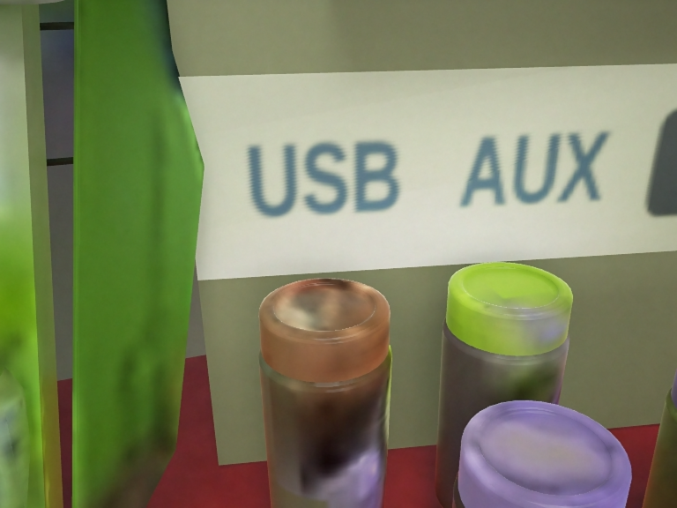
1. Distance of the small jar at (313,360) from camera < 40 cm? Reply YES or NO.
YES
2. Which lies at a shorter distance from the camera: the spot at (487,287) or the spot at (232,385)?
The spot at (487,287)
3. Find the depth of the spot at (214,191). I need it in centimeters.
21.2 cm
